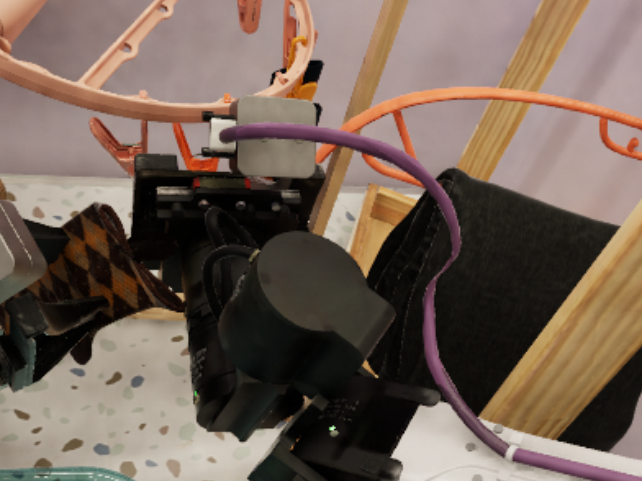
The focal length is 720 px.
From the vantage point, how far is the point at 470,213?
468 mm

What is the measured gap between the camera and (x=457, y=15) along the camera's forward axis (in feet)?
3.049

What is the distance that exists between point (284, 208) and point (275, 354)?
0.115 m

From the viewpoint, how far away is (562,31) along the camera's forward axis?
0.786 metres

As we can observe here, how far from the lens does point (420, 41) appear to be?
947 mm

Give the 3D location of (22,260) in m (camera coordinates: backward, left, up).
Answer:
(-0.339, 0.128, -0.009)

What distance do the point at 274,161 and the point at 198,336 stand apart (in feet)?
0.336

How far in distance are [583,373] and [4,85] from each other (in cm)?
73.5

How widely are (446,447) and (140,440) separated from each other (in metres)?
0.456

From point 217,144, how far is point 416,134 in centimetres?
74.5

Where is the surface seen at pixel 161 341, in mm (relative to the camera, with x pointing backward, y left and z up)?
(-823, 170, -111)

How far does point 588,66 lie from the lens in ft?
2.881

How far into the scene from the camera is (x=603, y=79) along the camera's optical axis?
854mm

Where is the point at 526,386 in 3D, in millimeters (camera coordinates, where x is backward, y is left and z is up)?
(-412, -122, -88)

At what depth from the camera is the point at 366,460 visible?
1.173 ft

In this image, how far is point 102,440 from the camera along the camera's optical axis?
0.728 metres

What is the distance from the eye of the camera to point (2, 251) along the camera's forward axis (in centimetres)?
33.5

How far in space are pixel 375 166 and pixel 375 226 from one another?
55.3 cm
